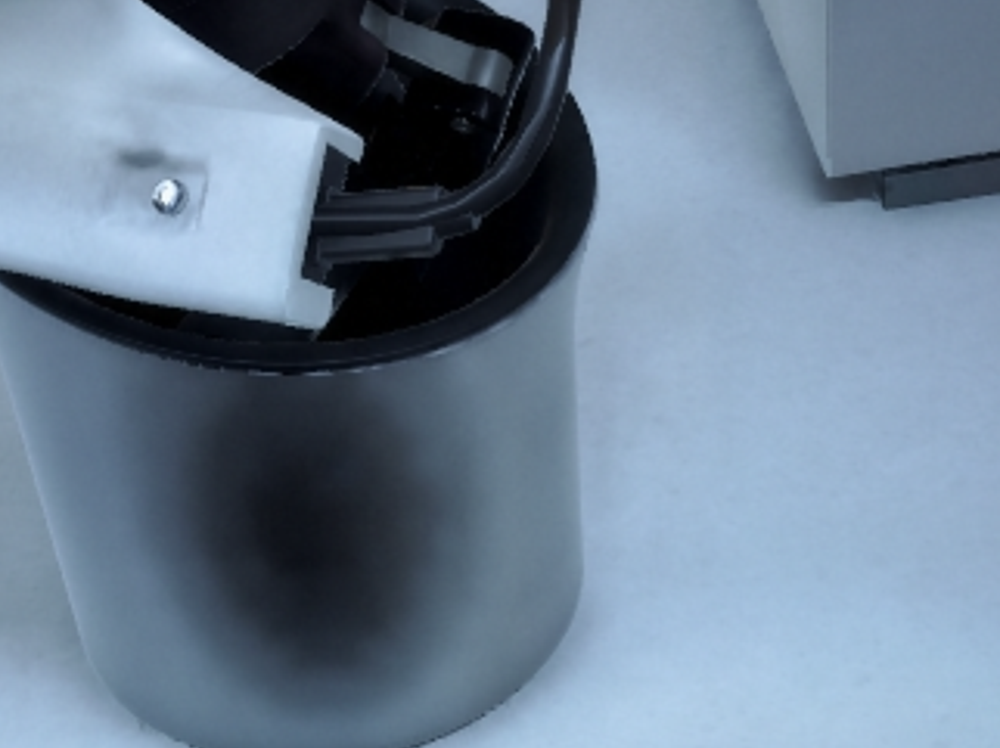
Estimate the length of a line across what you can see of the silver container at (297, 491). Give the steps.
True size ≈ 14.0 cm
Edge pixels: (49, 527), (580, 452)
Size in pixels = √((580 − 49)² + (527 − 452)²) = 536 px
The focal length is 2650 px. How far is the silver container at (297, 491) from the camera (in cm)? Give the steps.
Depth = focal length × true size ÷ size in pixels = 2650 × 14.0 ÷ 536 = 69.2 cm
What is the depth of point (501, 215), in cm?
71.0
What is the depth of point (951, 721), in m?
0.687
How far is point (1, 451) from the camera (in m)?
0.834
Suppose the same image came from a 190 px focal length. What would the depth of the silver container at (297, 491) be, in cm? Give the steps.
Depth = focal length × true size ÷ size in pixels = 190 × 14.0 ÷ 536 = 5.0 cm
